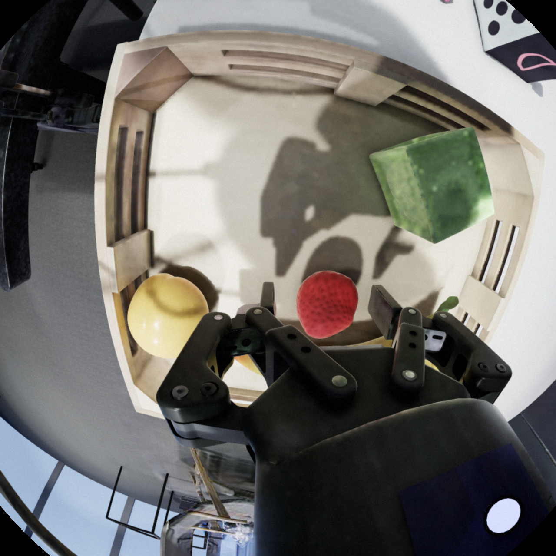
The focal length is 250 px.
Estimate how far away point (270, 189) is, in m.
0.157
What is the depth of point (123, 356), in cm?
15.3
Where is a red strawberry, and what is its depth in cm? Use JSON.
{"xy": [321, 312], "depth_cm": 14.4}
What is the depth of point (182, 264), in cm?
17.7
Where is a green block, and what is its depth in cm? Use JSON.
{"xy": [439, 187], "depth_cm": 10.5}
